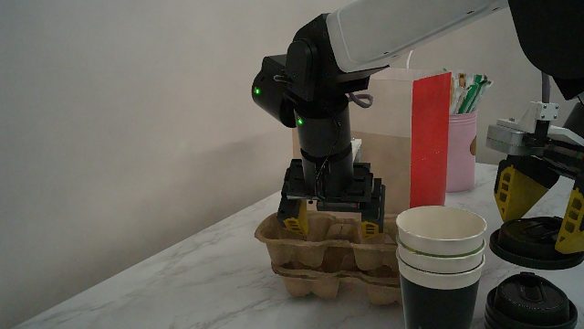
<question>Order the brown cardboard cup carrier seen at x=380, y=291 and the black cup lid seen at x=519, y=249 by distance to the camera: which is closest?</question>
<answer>the black cup lid</answer>
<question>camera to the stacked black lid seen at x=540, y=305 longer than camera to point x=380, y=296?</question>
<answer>no</answer>
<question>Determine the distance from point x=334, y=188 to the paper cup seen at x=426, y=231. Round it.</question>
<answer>11 centimeters</answer>
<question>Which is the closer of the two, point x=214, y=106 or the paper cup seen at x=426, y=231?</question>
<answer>the paper cup seen at x=426, y=231</answer>
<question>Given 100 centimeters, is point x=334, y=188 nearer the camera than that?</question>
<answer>yes</answer>
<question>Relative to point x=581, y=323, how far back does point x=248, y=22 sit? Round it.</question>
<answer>39 centimeters</answer>
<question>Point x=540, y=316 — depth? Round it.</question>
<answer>53 centimeters</answer>
